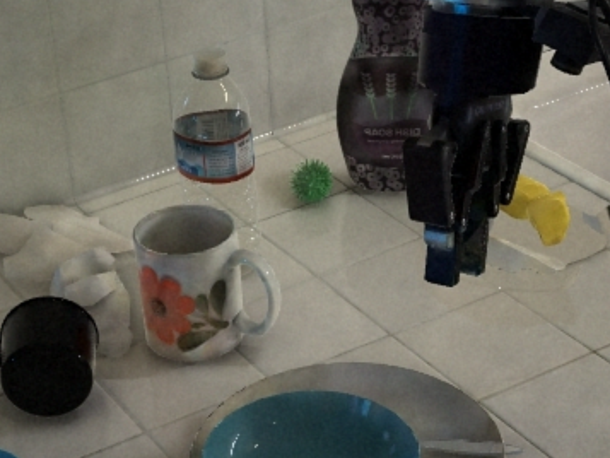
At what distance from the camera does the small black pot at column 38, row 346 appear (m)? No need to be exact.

1.2

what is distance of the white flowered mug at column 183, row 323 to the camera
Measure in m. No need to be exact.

1.2

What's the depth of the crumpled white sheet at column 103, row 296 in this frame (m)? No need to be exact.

1.3

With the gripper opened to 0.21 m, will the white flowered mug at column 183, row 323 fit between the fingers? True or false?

True

